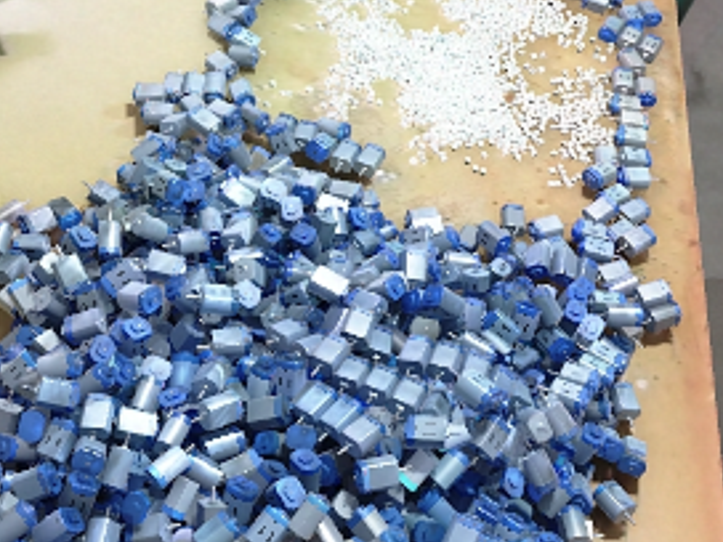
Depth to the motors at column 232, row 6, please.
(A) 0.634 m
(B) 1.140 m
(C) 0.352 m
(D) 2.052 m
(B) 1.140 m
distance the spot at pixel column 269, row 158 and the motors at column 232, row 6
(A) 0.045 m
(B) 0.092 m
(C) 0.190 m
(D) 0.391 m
(C) 0.190 m
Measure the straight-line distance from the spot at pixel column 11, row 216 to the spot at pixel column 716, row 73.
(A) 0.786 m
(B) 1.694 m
(B) 1.694 m
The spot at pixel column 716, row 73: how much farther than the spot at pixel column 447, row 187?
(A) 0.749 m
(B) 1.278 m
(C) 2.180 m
(B) 1.278 m
